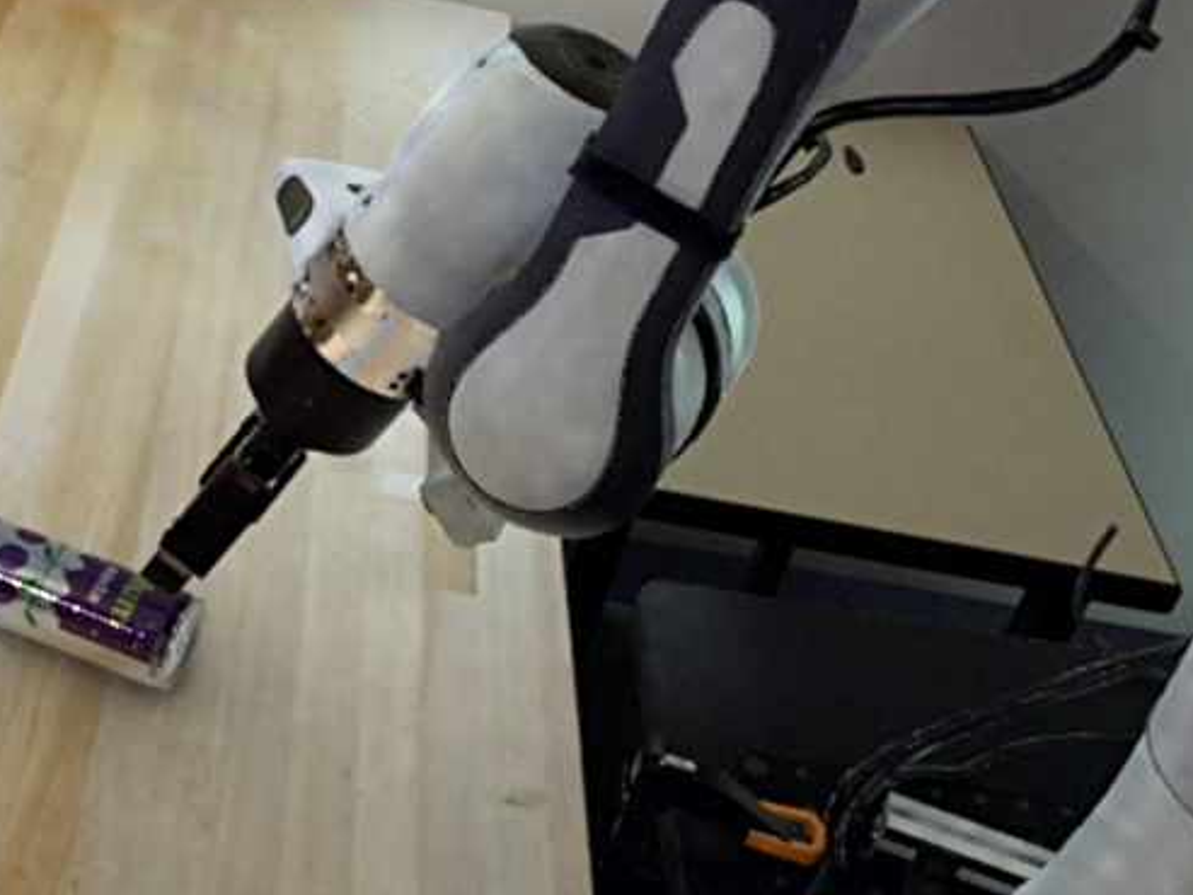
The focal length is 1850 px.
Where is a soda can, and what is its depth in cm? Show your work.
Location: (148, 651)
Edges: (52, 645), (89, 551)
Span in the image = √((89 - 52)² + (645 - 551)²) = 101 px
True span ≈ 5.2 cm
Depth = focal length × true span / span in the image = 1850 × 5.2 / 101 = 95.2 cm
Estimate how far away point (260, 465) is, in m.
0.85
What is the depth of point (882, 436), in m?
1.38
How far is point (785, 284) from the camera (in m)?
1.54
